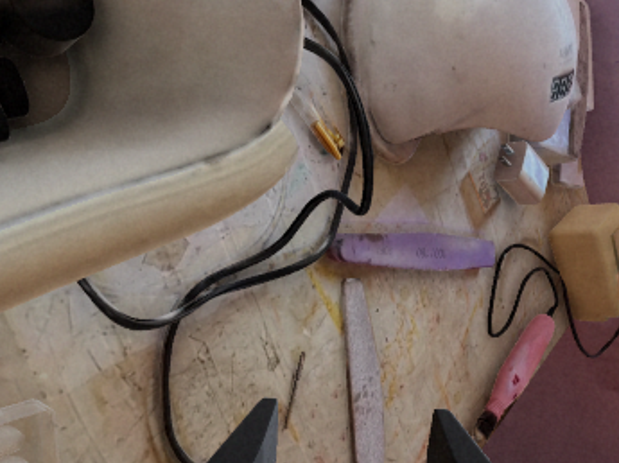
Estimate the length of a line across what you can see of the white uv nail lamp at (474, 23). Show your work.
True span ≈ 15.3 cm
Opposite edges: (342, 44), (570, 9)
Span in pixels = √((570 − 342)² + (44 − 9)²) = 231 px
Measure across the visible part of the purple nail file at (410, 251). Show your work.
True span ≈ 2.5 cm
Opposite edges: (410, 268), (411, 231)
Span in pixels = √((411 − 410)² + (268 − 231)²) = 37 px
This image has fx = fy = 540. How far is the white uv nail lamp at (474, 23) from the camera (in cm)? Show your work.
Distance = focal length × true span ÷ span in pixels = 540 × 15.3 ÷ 231 = 35.8 cm
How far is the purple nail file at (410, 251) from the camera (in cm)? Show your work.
Distance = focal length × true span ÷ span in pixels = 540 × 2.5 ÷ 37 = 36.5 cm
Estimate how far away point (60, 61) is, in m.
0.227
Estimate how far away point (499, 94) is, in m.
0.337
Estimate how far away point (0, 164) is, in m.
0.173
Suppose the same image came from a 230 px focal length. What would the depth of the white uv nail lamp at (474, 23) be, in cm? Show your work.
Distance = focal length × true span ÷ span in pixels = 230 × 15.3 ÷ 231 = 15.2 cm
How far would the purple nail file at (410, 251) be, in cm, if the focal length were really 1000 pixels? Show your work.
Distance = focal length × true span ÷ span in pixels = 1000 × 2.5 ÷ 37 = 67.6 cm
